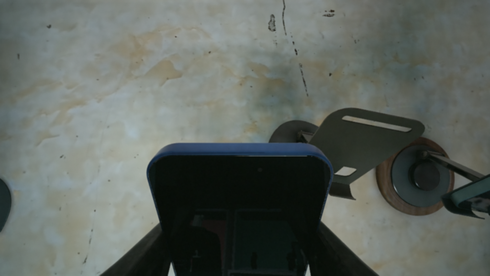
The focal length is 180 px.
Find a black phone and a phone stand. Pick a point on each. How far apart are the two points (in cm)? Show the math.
Black phone: at (244, 228), depth ≈ 8.0 cm
Phone stand: at (407, 170), depth ≈ 20.8 cm
Gap across the image ≈ 19.0 cm
Depth gap = 20.8 − 8.0 = 12.8 cm
Total distance = √(gap across the image² + depth gap²) = √(19.0² + 12.8²) = 22.9 cm
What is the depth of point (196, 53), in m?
0.217
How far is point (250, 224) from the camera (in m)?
0.079
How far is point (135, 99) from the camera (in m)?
0.208
